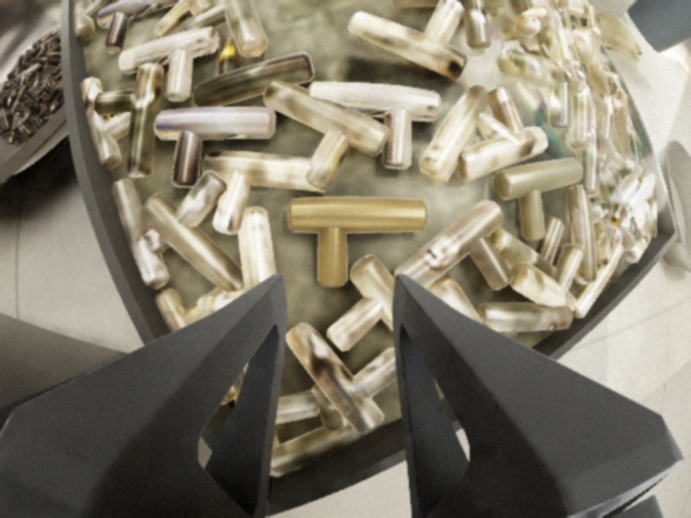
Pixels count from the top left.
So how far away from us is the t-shaped brass casting at <396, 216> in this picture in meters?
Approximately 0.110 m.
Of pixel <346, 440> and the black bin at <141, 309>, which is a longer way from the camera?
It's pixel <346, 440>.
How far is pixel <300, 432> from where the picture was taken in meters?
About 0.125 m from the camera.
distance camera pixel <513, 51>
(in meters)
Looks like 0.102 m.
Work out how far pixel <487, 216> is from the camera's viewpoint. (in meters)
Looks like 0.115 m.
depth of pixel <371, 219>
(in meters)
0.110 m or so.
What depth would a depth sensor at the camera report for pixel <421, 177> in meters?
Somewhere near 0.121 m.
Work out how far pixel <554, 45> is from the camera's viewpoint. (in meters)
Pixel <554, 45> sits about 0.109 m away.
